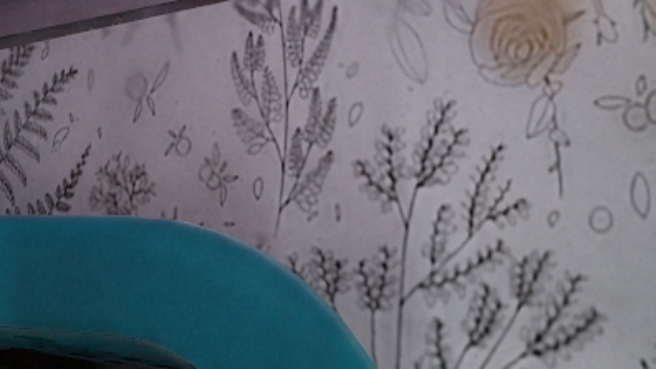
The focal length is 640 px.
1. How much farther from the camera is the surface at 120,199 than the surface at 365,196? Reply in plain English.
The range offset of the surface at 120,199 beyond the surface at 365,196 is 1.2 inches.
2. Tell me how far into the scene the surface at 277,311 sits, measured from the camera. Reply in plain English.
From the viewpoint of this photo, the surface at 277,311 is 2.9 inches away.
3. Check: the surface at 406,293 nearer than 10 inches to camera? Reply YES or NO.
YES
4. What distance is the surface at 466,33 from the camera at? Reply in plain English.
The estimated depth of the surface at 466,33 from the camera is 7.1 inches.
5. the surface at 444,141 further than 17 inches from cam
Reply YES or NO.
NO
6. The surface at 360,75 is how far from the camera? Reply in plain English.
The surface at 360,75 appears at a camera distance of 7.5 inches.
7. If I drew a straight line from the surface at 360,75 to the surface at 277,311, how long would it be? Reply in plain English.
The segment joining the surface at 360,75 and the surface at 277,311 has a length of 5.0 inches.
